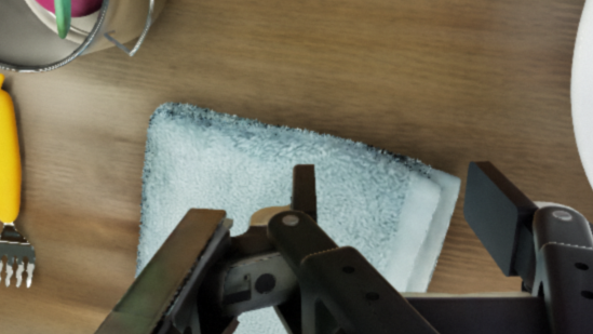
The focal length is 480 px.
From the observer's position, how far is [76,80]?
0.278 metres

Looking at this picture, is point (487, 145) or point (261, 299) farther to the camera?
point (487, 145)

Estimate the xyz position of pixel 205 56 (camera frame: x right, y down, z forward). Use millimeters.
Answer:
(-49, -60, 259)

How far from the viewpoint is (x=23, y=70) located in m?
0.207

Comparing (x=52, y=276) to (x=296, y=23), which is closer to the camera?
(x=296, y=23)

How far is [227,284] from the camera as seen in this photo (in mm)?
116

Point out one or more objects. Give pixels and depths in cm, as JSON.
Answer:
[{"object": "fork", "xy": [4, 200], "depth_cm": 30.3}]

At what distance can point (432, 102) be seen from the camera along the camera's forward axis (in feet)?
0.814

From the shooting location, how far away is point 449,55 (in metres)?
0.238

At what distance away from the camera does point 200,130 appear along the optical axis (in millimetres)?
246

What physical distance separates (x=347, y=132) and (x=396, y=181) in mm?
44

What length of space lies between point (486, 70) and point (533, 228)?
0.132 meters

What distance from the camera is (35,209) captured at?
1.045 ft

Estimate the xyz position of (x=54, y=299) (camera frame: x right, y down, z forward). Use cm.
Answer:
(-17.4, 9.6, 34.6)

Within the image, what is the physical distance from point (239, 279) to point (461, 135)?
173 millimetres

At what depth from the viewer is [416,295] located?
0.101 metres

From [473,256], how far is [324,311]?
199mm

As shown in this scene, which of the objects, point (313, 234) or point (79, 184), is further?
point (79, 184)
